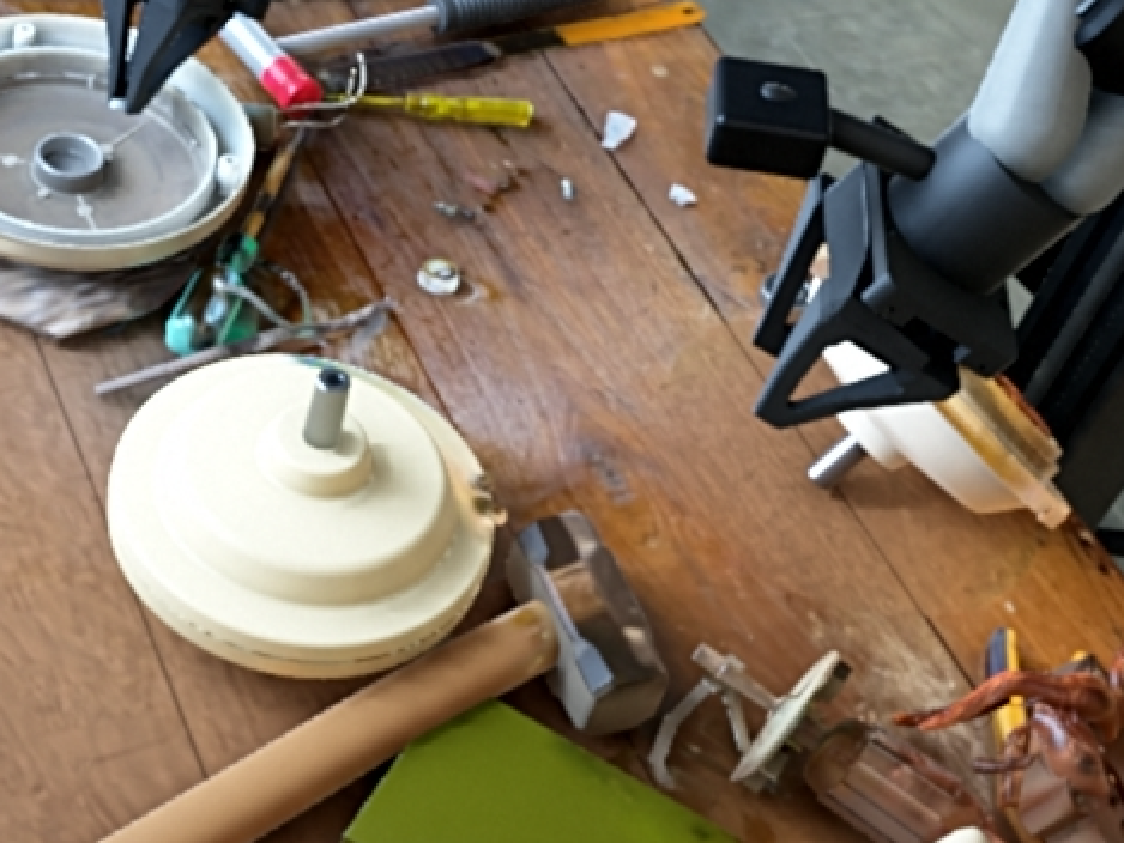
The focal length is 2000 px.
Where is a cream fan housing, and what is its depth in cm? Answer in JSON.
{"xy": [295, 561], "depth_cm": 87.7}
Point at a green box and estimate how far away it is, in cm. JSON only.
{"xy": [482, 829], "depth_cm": 86.6}
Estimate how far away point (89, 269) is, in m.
1.029
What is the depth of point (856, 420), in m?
1.042
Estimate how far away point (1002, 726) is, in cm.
96.4
